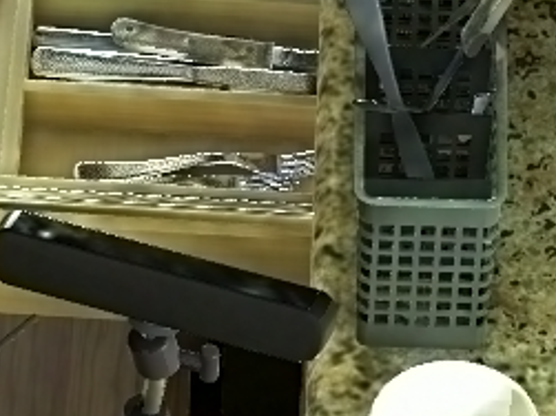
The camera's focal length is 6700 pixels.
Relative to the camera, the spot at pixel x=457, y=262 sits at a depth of 421 centimetres.
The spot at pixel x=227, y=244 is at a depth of 445 centimetres.
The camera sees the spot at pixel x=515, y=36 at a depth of 446 centimetres.
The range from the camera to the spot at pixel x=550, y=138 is 440 centimetres.
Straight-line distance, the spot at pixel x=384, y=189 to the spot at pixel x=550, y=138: 19 centimetres.
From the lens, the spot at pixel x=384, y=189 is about 425 centimetres away.
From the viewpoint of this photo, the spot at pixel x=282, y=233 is 444 centimetres away.
